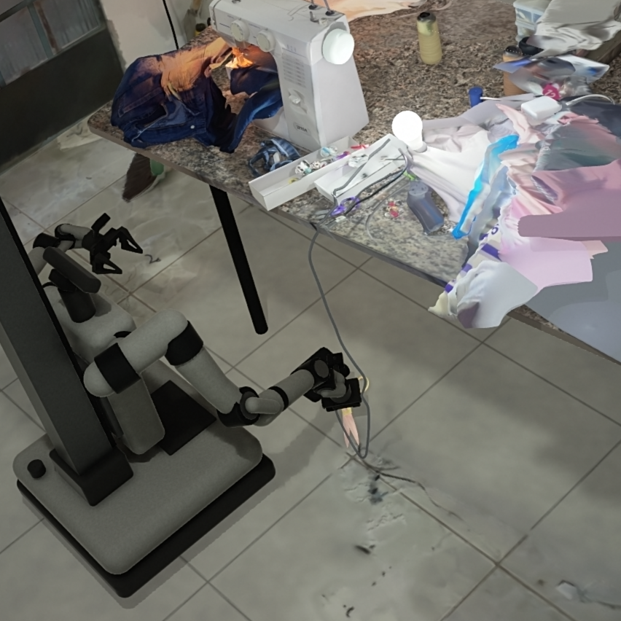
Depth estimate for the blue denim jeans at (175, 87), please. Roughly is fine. Around 10 feet
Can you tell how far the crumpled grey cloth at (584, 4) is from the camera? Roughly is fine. Around 9 feet
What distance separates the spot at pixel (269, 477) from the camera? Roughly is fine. Around 10 feet
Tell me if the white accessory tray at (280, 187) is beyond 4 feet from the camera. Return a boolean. True
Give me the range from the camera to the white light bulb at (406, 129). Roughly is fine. Around 8 feet
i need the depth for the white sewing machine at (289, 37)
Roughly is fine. Around 8 feet
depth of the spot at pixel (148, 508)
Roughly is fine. Around 10 feet
